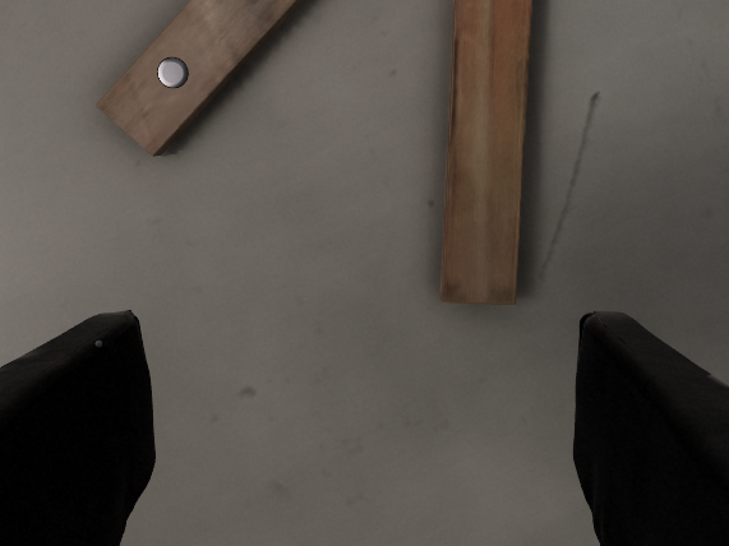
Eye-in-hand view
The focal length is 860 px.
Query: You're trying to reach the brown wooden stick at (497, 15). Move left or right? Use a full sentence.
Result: For alignment with the brown wooden stick at (497, 15), the direction of travel is right.
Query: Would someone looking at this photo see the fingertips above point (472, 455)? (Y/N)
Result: Y.
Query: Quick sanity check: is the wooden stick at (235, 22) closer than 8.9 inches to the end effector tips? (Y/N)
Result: Y
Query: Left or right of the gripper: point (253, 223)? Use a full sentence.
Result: Relative to the end effector, point (253, 223) falls on the left.
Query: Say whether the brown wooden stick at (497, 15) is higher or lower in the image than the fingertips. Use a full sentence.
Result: In the image, the brown wooden stick at (497, 15) appears higher than the fingertips.
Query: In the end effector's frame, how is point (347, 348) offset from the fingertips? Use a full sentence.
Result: In the end effector's own frame, reaching point (347, 348) takes a move of 0.4 inches left, 1.7 inches down and 3.2 inches forward.
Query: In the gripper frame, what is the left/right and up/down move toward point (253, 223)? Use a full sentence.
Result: The sideways and vertical offset from the gripper's axis to point (253, 223) is 1.2 inches left and 0.5 inches down.
